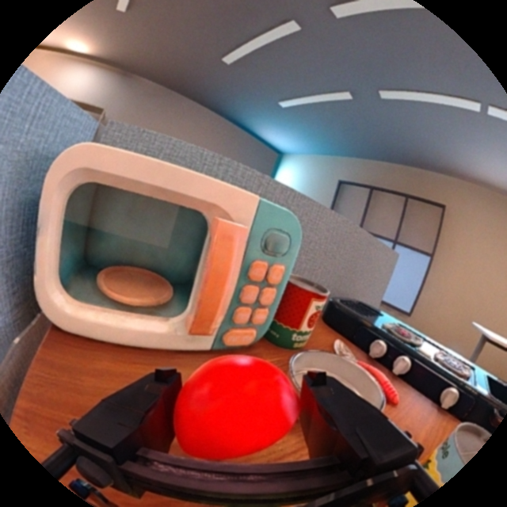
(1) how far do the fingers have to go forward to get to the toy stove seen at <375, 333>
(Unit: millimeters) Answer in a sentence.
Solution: Along the gripper's pointing direction, the toy stove seen at <375, 333> lies ahead of the fingertips by 202 millimeters.
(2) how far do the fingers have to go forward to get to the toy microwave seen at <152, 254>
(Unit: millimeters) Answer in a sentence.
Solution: Along the gripper's pointing direction, the toy microwave seen at <152, 254> lies ahead of the fingertips by 69 millimeters.
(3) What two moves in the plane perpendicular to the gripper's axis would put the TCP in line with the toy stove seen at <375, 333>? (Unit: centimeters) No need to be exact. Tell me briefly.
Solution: You'd move 19 centimeters right and 5 centimeters down.
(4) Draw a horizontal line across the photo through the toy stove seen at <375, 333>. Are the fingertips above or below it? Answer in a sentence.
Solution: In the photo, the fingertips are below the toy stove seen at <375, 333>.
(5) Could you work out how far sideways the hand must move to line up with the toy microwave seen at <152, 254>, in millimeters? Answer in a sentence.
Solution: In the left-right direction, the toy microwave seen at <152, 254> is displaced from the claw by 70 millimeters left.
